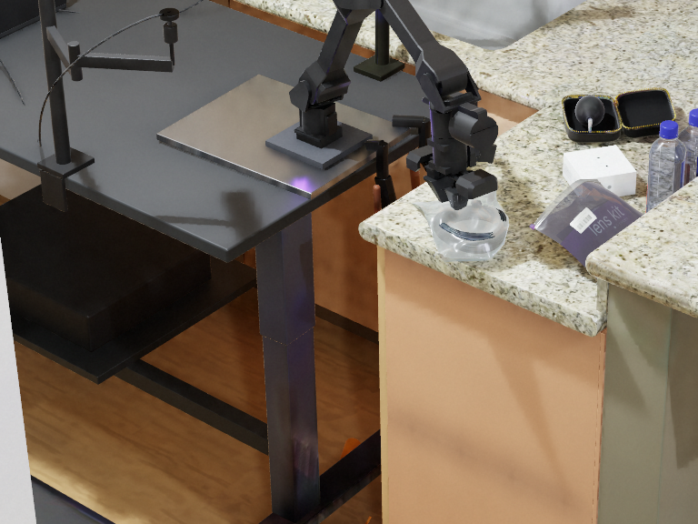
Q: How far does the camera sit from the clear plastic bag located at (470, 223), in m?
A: The clear plastic bag located at (470, 223) sits about 3.59m away.
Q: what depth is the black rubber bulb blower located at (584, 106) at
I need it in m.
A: About 3.92m.
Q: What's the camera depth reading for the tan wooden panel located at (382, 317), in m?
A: That's 3.81m.
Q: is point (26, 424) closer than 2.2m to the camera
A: Nope.
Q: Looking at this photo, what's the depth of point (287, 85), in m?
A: 4.16m.
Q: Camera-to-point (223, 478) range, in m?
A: It's about 4.48m away.
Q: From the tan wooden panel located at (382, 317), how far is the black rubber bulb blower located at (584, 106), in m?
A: Around 0.54m, point to point.
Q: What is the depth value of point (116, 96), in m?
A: It's 4.17m away.
